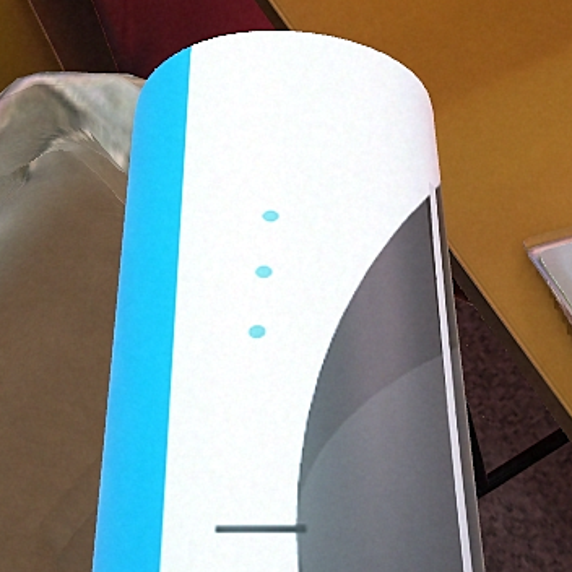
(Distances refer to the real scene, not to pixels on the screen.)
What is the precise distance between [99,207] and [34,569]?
53.0cm

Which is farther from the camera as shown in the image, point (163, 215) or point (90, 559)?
point (90, 559)

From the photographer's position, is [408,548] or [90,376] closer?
[408,548]

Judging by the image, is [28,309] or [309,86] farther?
[28,309]

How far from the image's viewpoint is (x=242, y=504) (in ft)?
0.226

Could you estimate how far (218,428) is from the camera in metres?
0.072

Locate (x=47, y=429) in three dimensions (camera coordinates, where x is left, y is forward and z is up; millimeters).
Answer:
(211, 607, -127)

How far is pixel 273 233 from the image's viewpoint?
0.259 feet

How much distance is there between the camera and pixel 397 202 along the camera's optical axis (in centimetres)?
8.6

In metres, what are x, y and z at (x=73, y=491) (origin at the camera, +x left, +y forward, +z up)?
(0.233, 0.759, -0.225)

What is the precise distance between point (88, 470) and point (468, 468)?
0.742 metres

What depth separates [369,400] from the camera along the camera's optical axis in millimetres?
74

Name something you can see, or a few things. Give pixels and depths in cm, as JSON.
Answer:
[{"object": "white cylinder", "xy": [259, 184], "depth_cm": 8.1}]

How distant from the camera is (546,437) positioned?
806mm

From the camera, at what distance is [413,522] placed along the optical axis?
0.072 m

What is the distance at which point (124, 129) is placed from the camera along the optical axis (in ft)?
0.654

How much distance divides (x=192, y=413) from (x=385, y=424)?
21 millimetres

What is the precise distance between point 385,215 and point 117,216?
0.998ft
